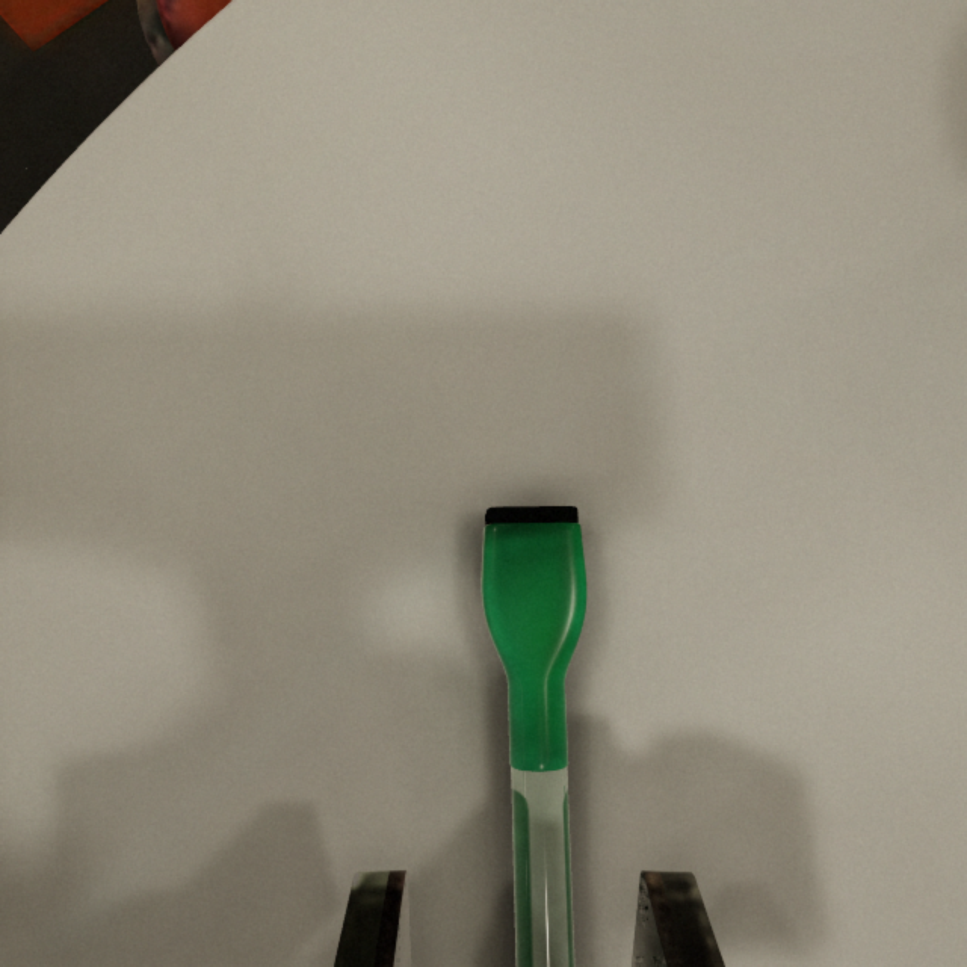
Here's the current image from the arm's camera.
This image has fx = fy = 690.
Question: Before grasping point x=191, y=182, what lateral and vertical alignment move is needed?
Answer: Go 7.3 centimetres to the left and 10.6 centimetres up.

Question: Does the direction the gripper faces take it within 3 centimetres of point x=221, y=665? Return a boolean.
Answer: false

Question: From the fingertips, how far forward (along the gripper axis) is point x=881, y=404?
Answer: 7.0 centimetres along the approach axis.

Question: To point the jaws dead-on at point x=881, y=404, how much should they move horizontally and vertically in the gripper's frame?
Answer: The in-plane displacement from the gripper axis to point x=881, y=404 amounts to 7.9 centimetres to the right and 6.0 centimetres up.

